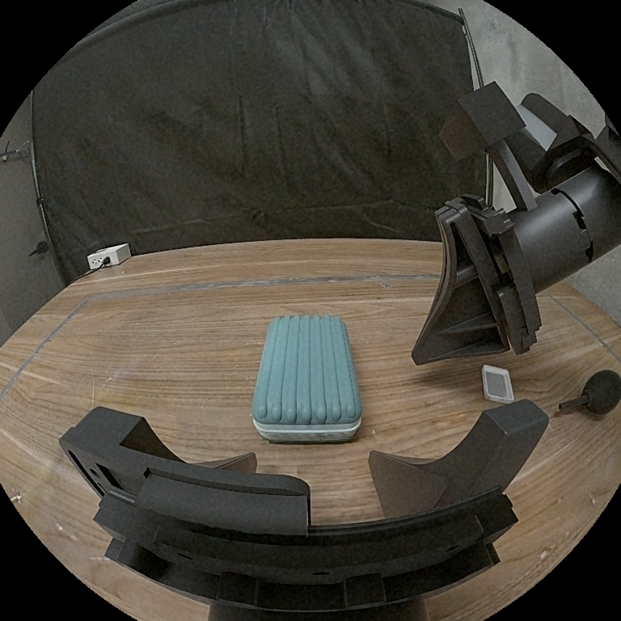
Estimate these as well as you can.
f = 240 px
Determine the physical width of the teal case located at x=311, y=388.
About 2.9 inches
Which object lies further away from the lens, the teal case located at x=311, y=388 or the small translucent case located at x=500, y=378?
The small translucent case
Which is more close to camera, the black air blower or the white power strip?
The black air blower
